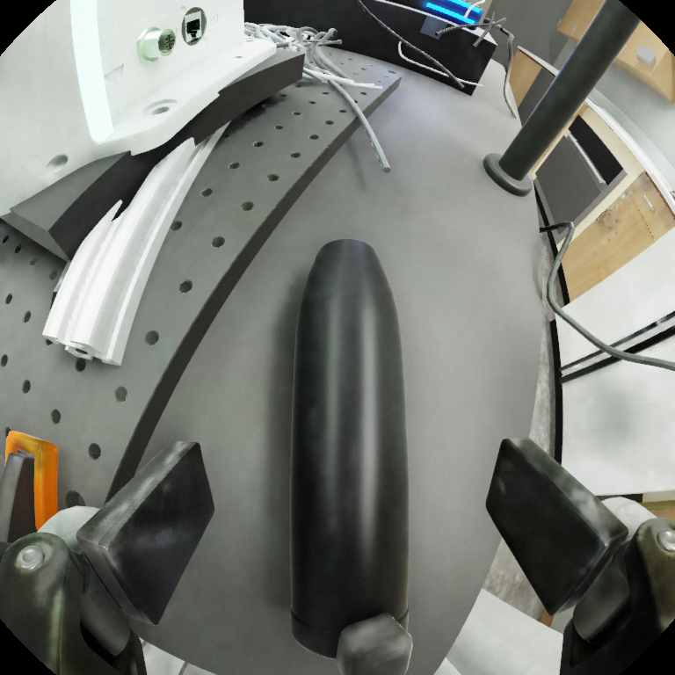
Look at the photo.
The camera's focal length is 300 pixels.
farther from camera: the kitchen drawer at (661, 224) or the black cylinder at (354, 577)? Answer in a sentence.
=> Looking at the kitchen drawer at (661, 224) and the black cylinder at (354, 577), the one further back is the kitchen drawer.
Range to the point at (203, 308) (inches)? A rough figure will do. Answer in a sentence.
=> From the viewpoint of this photo, the point at (203, 308) is 4 in away.
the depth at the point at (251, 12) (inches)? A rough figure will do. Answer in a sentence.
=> The camera is separated from the point at (251, 12) by 10 in.
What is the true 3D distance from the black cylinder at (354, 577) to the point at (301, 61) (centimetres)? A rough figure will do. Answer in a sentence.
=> Between the black cylinder at (354, 577) and the point at (301, 61), the distance is 28 cm.
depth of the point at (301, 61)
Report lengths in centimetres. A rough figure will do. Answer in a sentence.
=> The camera sees the point at (301, 61) at a depth of 15 cm.
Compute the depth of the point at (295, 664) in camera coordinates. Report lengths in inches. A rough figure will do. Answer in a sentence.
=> In this image, the depth of the point at (295, 664) is roughly 3 in.
